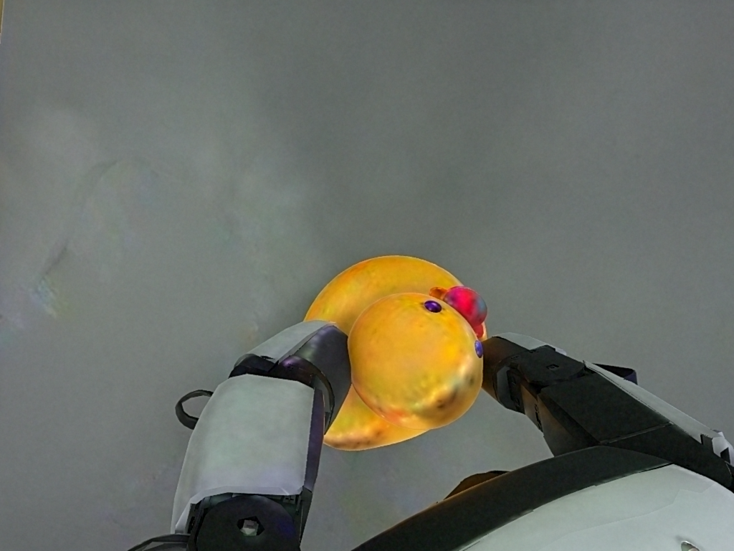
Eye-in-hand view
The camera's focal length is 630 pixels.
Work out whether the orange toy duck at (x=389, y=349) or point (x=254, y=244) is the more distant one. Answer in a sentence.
My answer is point (x=254, y=244).
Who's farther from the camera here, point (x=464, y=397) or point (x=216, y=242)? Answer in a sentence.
Point (x=216, y=242) lies farther out.
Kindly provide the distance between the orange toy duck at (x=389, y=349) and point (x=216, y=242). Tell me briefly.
Just about 129 mm.
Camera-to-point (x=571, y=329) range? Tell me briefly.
About 284 mm.
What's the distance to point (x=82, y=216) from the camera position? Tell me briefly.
Close to 277 mm.
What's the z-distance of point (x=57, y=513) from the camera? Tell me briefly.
Roughly 313 mm from the viewpoint.
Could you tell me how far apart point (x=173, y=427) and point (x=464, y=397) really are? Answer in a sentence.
I get 172 mm.
